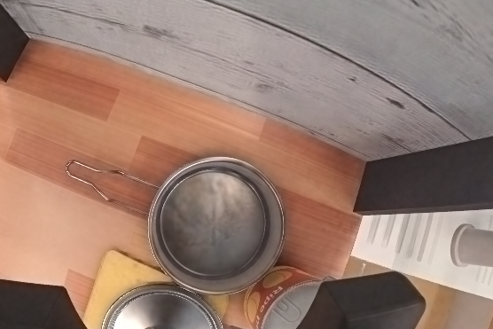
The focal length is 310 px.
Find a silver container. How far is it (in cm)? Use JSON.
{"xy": [235, 236], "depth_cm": 23.4}
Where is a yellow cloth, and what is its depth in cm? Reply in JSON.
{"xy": [131, 271], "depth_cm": 22.1}
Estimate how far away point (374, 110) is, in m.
0.161
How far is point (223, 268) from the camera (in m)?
0.231
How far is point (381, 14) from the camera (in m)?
0.089
